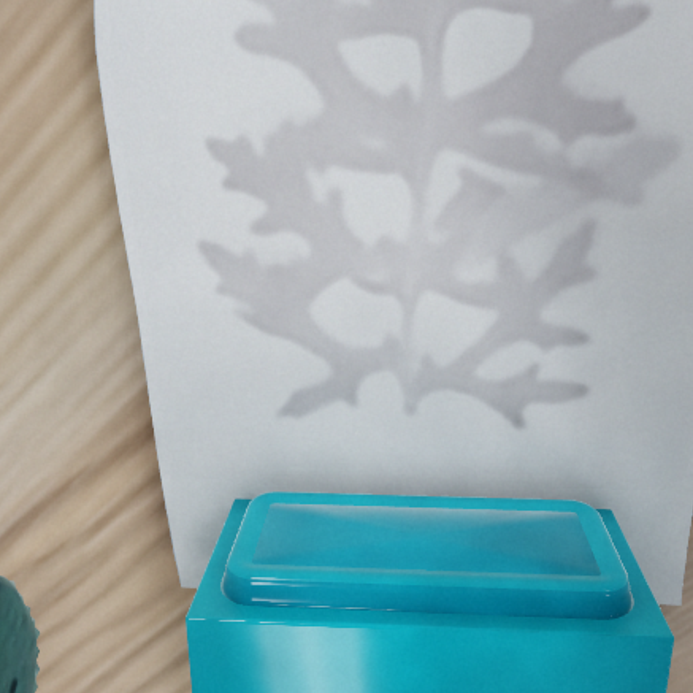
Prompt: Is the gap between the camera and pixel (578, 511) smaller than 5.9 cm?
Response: nope

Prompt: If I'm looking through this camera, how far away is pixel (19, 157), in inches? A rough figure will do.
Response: 5 in from the camera.

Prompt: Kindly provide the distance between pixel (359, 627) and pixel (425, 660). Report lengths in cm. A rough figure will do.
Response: Straight line: 1 cm.

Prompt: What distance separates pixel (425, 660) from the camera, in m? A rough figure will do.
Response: I'd estimate 0.10 m.

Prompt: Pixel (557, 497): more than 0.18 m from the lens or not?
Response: nope

